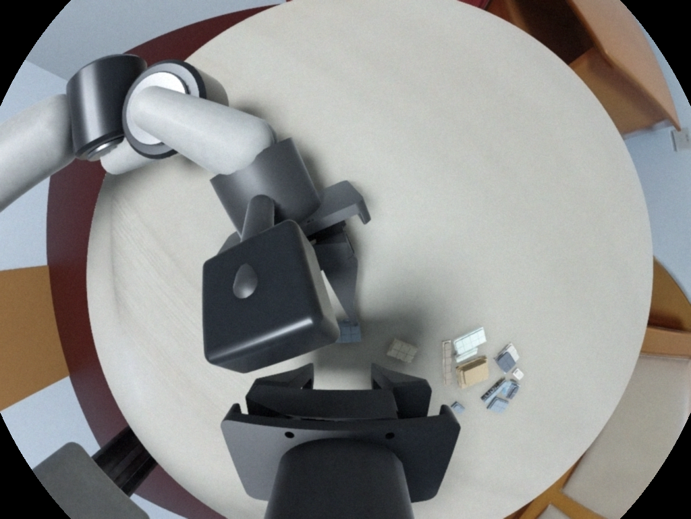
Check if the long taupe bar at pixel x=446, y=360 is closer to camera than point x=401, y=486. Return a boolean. false
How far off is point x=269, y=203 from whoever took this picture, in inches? around 4.8 inches
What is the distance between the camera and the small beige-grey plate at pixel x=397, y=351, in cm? around 21.3 centimetres
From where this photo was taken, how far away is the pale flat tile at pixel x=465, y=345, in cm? around 21.1 centimetres
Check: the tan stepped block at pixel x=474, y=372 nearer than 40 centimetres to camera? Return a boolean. true
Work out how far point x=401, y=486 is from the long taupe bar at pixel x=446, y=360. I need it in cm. around 16.0 centimetres
